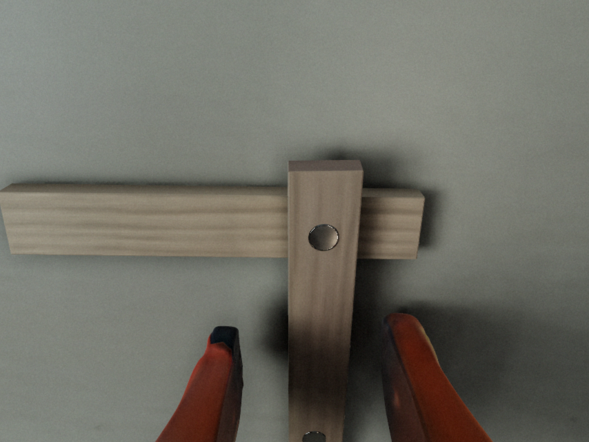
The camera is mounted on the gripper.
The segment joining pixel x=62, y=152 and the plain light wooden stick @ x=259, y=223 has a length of 54 millimetres.
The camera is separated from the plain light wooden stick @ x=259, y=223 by 127 millimetres.
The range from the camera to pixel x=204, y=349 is 151 millimetres.
